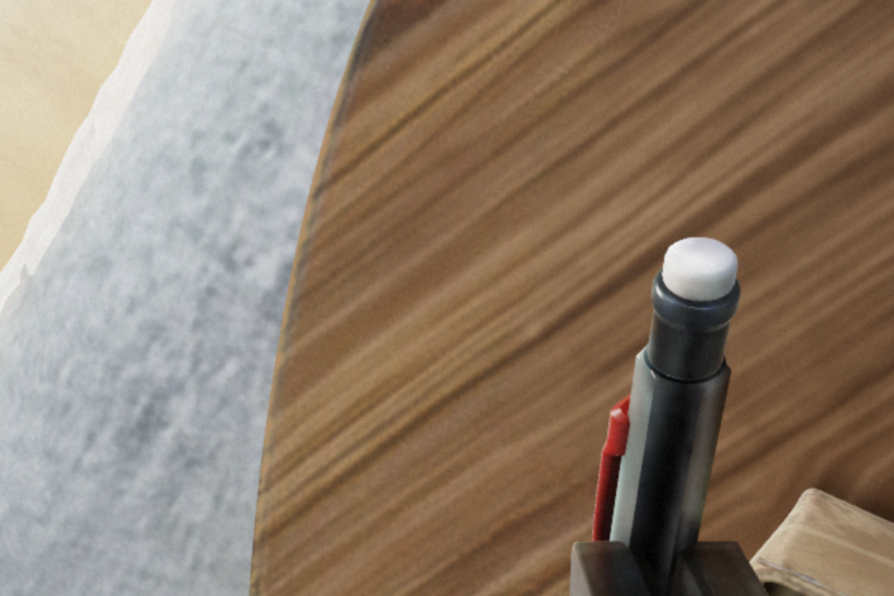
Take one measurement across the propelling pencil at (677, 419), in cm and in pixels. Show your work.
Actual span ≈ 1.0 cm
Endpoints: (613, 407), (719, 428)
Apparent span = √((719 − 613)² + (428 − 407)²) = 108 px
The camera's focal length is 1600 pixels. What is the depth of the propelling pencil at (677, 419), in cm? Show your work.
Depth = focal length × actual span / apparent span = 1600 × 1.0 / 108 = 14.8 cm
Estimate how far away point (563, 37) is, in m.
0.377
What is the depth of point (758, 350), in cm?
37.1
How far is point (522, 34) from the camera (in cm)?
38.0
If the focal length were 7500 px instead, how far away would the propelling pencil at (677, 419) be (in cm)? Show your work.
Depth = focal length × actual span / apparent span = 7500 × 1.0 / 108 = 69.4 cm
